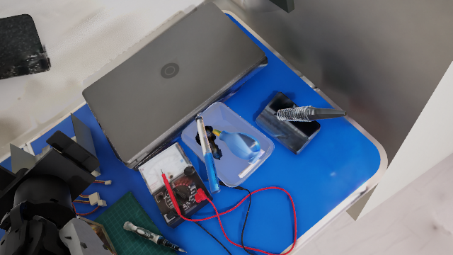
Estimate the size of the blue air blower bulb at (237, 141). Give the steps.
True span ≈ 9.3 cm
Edges: (223, 130), (259, 157)
Apparent span = √((259 − 223)² + (157 − 130)²) = 45 px
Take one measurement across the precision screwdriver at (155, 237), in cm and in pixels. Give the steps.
True span ≈ 13.9 cm
Edges: (123, 223), (186, 252)
Apparent span = √((186 − 123)² + (252 − 223)²) = 69 px
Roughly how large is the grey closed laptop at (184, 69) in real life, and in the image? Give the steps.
True span ≈ 38.7 cm
Edges: (104, 131), (239, 28)
Apparent span = √((239 − 104)² + (131 − 28)²) = 170 px
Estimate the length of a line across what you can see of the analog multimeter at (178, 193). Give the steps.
True span ≈ 14.7 cm
Edges: (155, 155), (192, 215)
Apparent span = √((192 − 155)² + (215 − 155)²) = 70 px
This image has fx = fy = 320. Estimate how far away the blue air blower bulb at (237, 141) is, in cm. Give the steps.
Depth = focal length × true span ÷ apparent span = 320 × 9.3 ÷ 45 = 66.1 cm
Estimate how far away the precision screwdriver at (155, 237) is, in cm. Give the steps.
Depth = focal length × true span ÷ apparent span = 320 × 13.9 ÷ 69 = 64.5 cm
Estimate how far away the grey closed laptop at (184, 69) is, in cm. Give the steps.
Depth = focal length × true span ÷ apparent span = 320 × 38.7 ÷ 170 = 72.8 cm
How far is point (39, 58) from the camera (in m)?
0.866
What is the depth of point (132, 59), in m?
0.788
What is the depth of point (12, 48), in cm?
80.9
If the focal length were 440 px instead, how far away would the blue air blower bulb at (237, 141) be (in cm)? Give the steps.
Depth = focal length × true span ÷ apparent span = 440 × 9.3 ÷ 45 = 90.9 cm
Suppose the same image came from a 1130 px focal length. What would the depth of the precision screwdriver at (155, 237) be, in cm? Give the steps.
Depth = focal length × true span ÷ apparent span = 1130 × 13.9 ÷ 69 = 227.6 cm
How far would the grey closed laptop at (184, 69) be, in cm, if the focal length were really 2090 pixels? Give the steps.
Depth = focal length × true span ÷ apparent span = 2090 × 38.7 ÷ 170 = 475.8 cm
